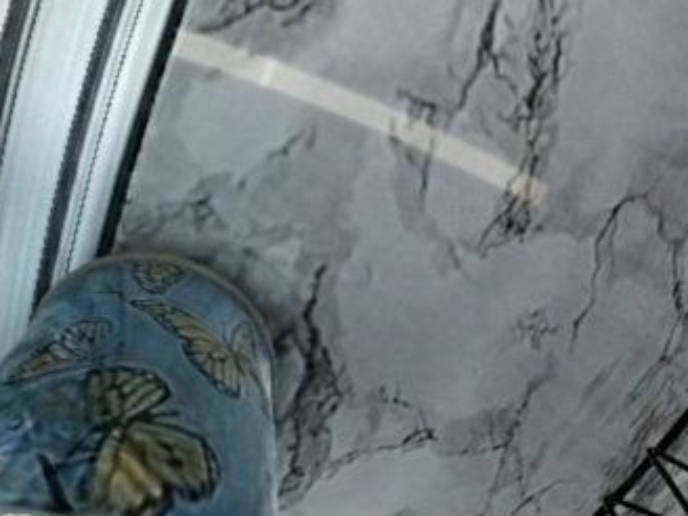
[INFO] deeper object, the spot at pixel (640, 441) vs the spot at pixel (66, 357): spot at pixel (640, 441)
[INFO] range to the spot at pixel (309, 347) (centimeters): 19.9
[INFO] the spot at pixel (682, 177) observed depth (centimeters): 19.2
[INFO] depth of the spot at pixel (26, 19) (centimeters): 15.7
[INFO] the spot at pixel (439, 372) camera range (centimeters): 20.8
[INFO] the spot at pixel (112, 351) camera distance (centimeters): 11.9
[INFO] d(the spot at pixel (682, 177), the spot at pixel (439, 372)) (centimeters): 11.5
